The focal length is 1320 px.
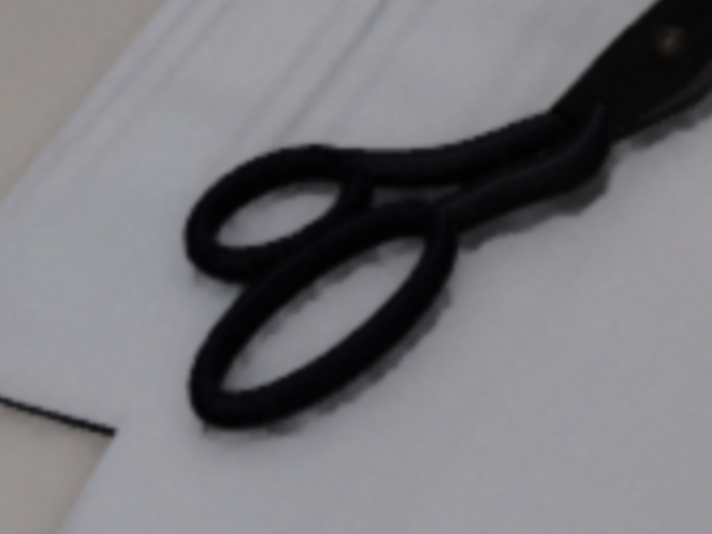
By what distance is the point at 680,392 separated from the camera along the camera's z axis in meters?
0.299

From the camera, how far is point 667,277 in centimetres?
32.0

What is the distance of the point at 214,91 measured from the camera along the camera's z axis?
38.3cm

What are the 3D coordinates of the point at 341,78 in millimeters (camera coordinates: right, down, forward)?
(-4, -55, 380)

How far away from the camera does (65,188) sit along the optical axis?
36.4 cm

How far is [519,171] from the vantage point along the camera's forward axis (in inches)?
12.92

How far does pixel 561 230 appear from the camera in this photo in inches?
13.12

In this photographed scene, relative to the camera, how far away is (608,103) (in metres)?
0.339

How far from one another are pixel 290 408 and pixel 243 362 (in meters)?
0.024

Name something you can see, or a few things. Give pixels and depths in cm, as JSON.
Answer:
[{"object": "black fabric scissors", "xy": [514, 163], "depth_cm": 33.2}]

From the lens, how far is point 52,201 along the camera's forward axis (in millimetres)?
361

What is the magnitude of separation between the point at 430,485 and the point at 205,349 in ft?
0.199

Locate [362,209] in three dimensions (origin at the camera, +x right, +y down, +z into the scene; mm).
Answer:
(1, -15, 333)
